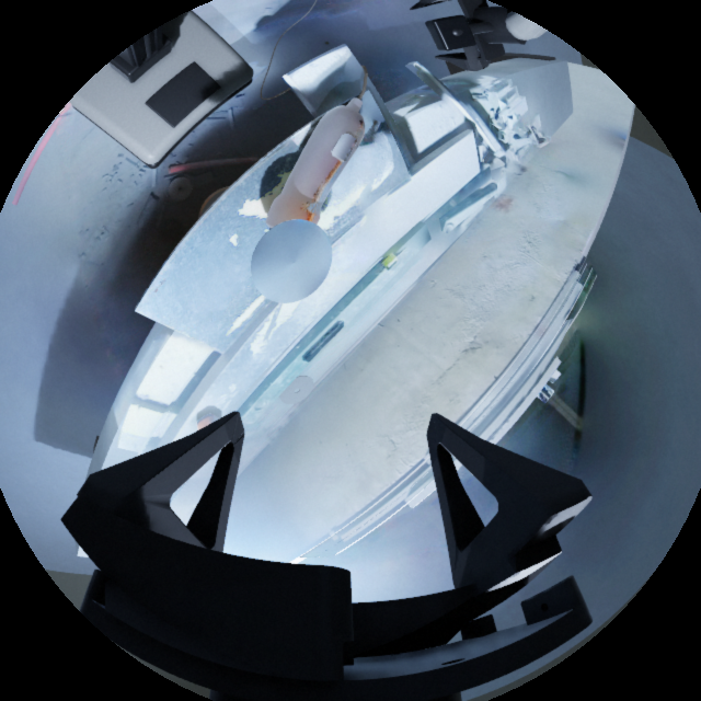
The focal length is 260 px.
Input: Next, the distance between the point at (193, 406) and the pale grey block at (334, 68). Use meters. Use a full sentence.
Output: From the point at (193, 406) to the pale grey block at (334, 68) it is 0.684 metres.
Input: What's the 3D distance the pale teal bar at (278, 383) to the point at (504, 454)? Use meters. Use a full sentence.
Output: The pale teal bar at (278, 383) and the point at (504, 454) sit about 0.529 metres from each other.
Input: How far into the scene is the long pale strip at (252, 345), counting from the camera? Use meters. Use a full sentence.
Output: From the lens, the long pale strip at (252, 345) is about 0.477 metres away.
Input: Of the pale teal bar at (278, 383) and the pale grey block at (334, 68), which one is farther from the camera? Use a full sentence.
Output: From the camera's viewpoint, the farther of the pale grey block at (334, 68) and the pale teal bar at (278, 383) is the pale teal bar.
